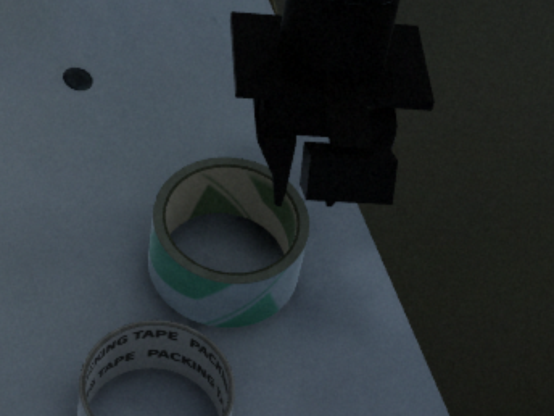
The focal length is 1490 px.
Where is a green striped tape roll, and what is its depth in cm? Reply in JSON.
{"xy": [214, 186], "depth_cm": 89.2}
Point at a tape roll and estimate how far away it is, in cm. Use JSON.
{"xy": [187, 342], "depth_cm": 81.8}
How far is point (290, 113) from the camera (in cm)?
76.1
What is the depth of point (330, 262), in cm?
90.6
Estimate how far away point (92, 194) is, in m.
0.913
